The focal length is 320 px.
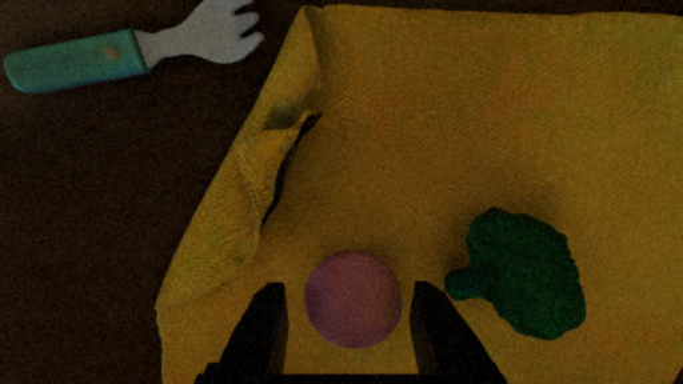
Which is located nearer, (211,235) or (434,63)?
(434,63)

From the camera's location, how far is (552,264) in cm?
11.2

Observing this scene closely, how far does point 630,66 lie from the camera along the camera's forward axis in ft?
0.402

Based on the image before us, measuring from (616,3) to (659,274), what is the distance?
132 millimetres

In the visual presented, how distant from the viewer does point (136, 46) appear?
0.117m

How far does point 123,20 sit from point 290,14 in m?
0.064

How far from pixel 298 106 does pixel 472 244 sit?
3.35 inches

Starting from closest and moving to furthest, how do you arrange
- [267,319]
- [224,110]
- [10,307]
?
[267,319], [224,110], [10,307]

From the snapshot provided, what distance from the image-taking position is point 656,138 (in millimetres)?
134

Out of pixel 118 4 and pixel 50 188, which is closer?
pixel 118 4

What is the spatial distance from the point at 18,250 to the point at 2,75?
87 millimetres

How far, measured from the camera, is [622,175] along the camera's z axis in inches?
5.56

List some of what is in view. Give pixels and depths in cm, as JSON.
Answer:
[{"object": "green toy broccoli", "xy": [542, 284], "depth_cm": 10.9}, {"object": "pink ball", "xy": [334, 295], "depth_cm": 12.7}]

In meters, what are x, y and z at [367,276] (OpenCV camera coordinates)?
(0.011, 0.035, 0.132)

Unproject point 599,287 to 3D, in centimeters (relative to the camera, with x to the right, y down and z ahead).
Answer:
(13.2, 4.9, 16.5)

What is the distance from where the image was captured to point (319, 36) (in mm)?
121

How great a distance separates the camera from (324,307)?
12.8 centimetres

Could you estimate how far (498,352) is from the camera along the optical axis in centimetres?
18.3
